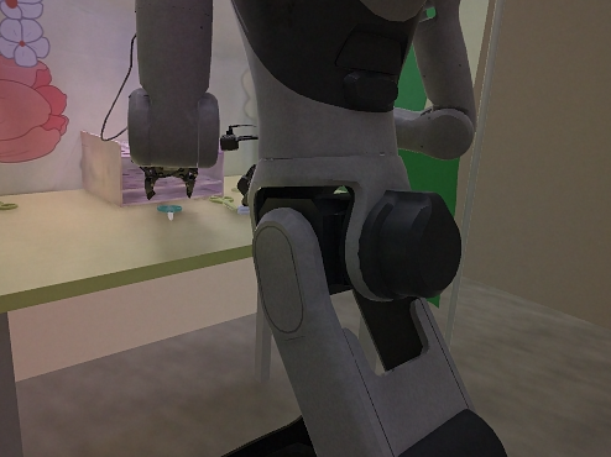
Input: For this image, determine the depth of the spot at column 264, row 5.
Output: 66.4 cm
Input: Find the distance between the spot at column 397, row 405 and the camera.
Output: 68.2 cm
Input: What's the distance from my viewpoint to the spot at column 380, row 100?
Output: 70.2 cm
